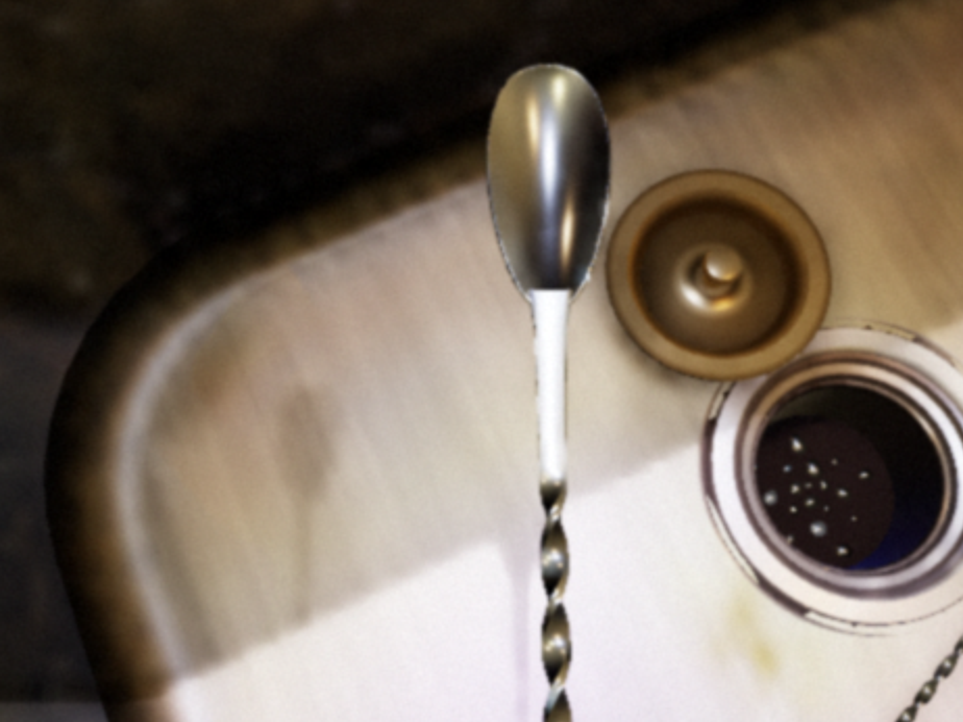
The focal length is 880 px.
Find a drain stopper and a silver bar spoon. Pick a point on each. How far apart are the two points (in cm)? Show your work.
Drain stopper: pixel (741, 272), depth ~ 32.5 cm
Silver bar spoon: pixel (557, 170), depth ~ 14.0 cm
Gap across the image ~ 8.1 cm
Depth gap = 32.5 - 14.0 = 18.5 cm
Straight-line distance = sqrt(gap across the image**2 + depth gap**2) = sqrt(8.1**2 + 18.5**2) = 20.2 cm
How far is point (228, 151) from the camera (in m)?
0.28
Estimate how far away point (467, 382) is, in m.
0.32
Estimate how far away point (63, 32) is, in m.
0.22
